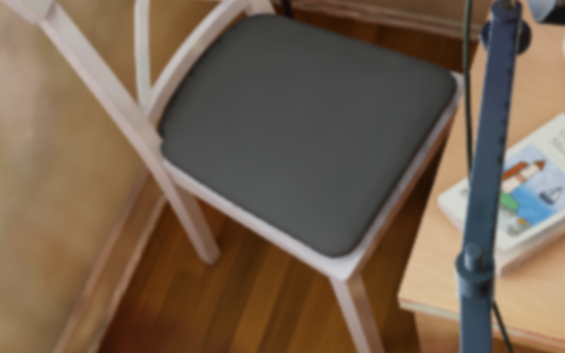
From the viewpoint of this photo, the chair at pixel (298,97) is 165 cm away.
Comparing how far the spot at pixel (297,202) and the spot at pixel (519,128) are from the camera, the nearer is the spot at pixel (519,128).
Seen from the camera, the spot at pixel (252,302) lies further off than the spot at pixel (359,216) by about 49 cm.
